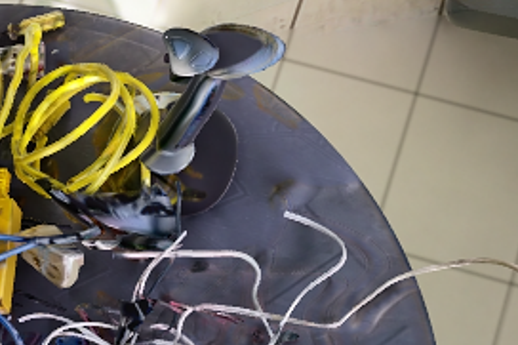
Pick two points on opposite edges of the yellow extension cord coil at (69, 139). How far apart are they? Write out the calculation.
Real span: about 14.8 cm
Opposite edges: (39, 194), (108, 69)
Span in pixels = sqrt((108 - 39)^2 + (194 - 69)^2) = 143 px
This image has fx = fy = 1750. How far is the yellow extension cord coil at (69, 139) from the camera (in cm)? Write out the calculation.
Distance = focal length * real span / span in pixels = 1750 * 14.8 / 143 = 181.1 cm
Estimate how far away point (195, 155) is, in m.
1.828
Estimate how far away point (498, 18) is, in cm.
266.2
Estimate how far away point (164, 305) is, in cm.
182.8
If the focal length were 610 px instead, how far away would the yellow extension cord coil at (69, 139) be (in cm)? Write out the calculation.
Distance = focal length * real span / span in pixels = 610 * 14.8 / 143 = 63.1 cm
